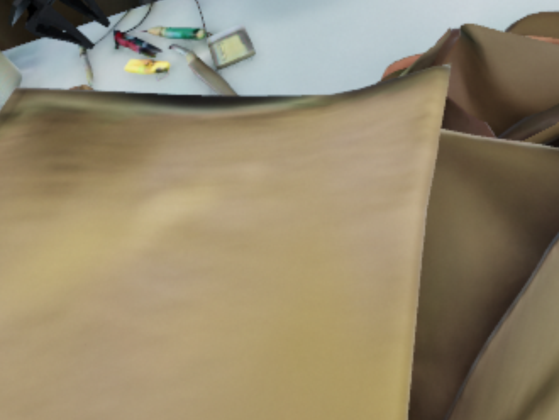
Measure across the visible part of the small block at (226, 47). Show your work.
Real size ≈ 5.8 cm
Edge pixels: (212, 54), (250, 38)
Size in pixels = √((250 − 212)² + (54 − 38)²) = 41 px
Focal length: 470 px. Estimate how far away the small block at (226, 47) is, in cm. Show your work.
Distance from the camera = focal length × real size ÷ size in pixels = 470 × 5.8 ÷ 41 = 66.5 cm
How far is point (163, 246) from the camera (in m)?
0.209
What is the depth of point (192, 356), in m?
0.181
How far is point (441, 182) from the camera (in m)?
0.260
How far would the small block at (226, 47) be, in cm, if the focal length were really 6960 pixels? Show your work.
Distance from the camera = focal length × real size ÷ size in pixels = 6960 × 5.8 ÷ 41 = 984.6 cm
